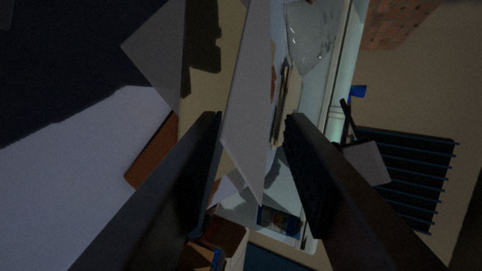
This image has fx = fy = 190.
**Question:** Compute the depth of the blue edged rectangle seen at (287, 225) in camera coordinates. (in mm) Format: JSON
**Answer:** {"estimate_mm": 743}

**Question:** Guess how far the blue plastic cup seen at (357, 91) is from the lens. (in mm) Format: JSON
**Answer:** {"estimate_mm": 809}

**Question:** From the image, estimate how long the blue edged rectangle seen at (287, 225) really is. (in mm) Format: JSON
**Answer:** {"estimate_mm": 168}

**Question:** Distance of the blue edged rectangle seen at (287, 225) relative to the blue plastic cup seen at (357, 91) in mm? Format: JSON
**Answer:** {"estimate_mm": 611}

